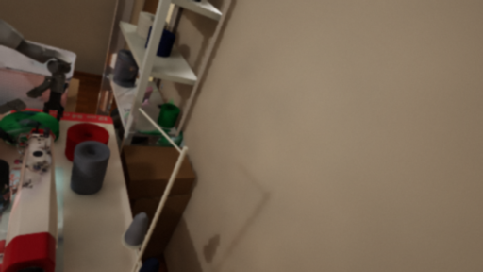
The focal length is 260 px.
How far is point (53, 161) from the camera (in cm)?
92.1
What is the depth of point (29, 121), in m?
1.21
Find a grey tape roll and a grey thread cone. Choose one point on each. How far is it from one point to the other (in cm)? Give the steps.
Grey tape roll: at (93, 169), depth ≈ 103.2 cm
Grey thread cone: at (138, 231), depth ≈ 85.5 cm
Gap across the image ≈ 30.6 cm
Depth gap = 103.2 − 85.5 = 17.7 cm
Total distance = √(gap across the image² + depth gap²) = √(30.6² + 17.7²) = 35.4 cm
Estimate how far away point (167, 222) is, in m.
1.63
